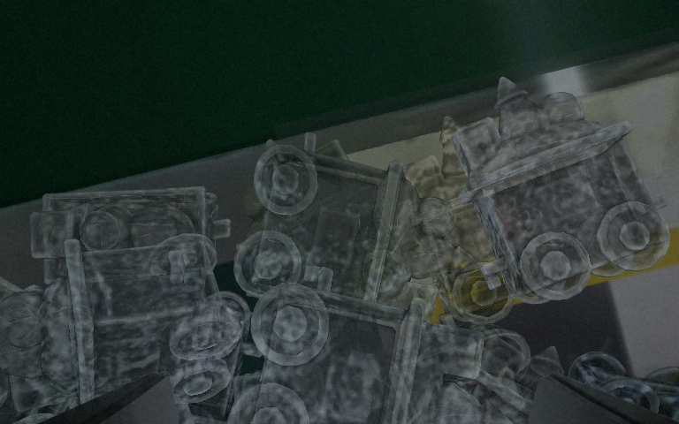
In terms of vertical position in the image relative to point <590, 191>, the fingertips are further down.
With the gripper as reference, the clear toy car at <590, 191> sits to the right.
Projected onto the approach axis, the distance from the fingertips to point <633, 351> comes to 4.7 inches.
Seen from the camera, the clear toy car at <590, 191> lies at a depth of 8.9 inches.
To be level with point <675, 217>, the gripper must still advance 6.1 inches.
